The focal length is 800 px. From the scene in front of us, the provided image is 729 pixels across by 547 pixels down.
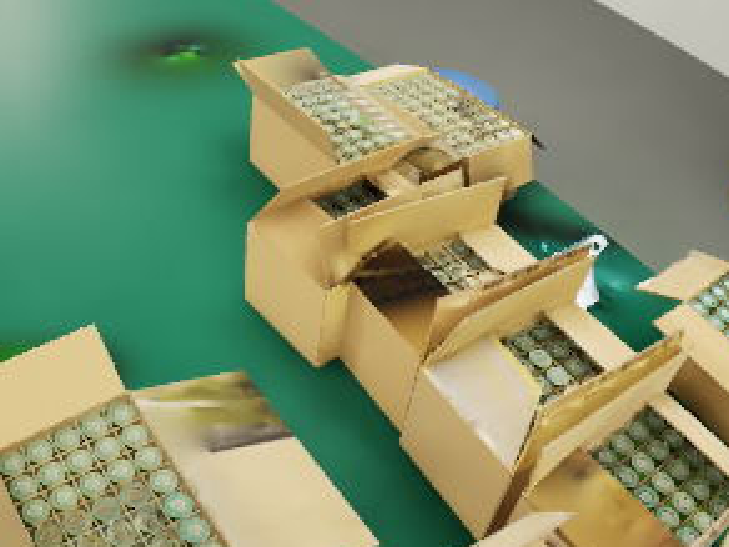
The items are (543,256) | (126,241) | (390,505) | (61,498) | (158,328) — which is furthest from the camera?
(543,256)

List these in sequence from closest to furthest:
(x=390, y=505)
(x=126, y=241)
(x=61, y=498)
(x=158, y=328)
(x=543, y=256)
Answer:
(x=61, y=498) → (x=390, y=505) → (x=158, y=328) → (x=126, y=241) → (x=543, y=256)

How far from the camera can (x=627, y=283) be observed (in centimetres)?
145.3

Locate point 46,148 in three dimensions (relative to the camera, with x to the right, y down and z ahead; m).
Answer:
(-0.651, -0.268, 1.552)

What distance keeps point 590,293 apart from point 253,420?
71.2 centimetres

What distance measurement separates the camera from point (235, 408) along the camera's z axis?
3.065 ft

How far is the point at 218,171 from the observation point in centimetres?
154.9

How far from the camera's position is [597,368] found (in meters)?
1.058

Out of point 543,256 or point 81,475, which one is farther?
point 543,256

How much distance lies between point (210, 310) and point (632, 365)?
0.656 metres

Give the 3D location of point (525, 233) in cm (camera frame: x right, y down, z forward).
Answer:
(31.0, -7.9, 152.3)

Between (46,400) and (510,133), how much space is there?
1.006 metres

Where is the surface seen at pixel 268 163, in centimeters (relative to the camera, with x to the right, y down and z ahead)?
(-18.4, -21.3, 152.8)

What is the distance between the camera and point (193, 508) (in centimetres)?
82.0

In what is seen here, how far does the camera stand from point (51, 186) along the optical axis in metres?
1.456

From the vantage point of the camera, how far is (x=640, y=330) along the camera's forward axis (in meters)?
1.357

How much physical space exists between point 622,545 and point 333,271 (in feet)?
1.715

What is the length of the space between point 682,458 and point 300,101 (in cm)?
94.6

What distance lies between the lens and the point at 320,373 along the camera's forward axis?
3.884 ft

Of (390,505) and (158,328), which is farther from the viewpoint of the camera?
(158,328)

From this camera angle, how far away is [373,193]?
1.295 m

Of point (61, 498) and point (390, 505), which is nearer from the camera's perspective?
point (61, 498)

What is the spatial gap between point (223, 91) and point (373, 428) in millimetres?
993
